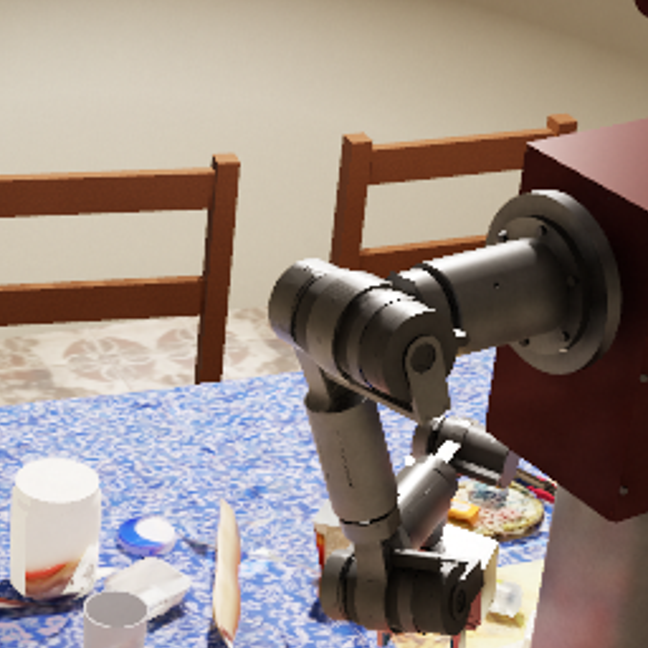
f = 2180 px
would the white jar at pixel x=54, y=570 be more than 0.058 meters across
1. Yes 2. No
1
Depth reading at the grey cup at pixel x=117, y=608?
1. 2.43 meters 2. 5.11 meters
1
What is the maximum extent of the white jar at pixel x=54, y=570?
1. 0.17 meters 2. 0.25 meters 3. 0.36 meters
1
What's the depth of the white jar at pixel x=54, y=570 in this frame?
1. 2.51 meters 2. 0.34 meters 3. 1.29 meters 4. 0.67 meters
1
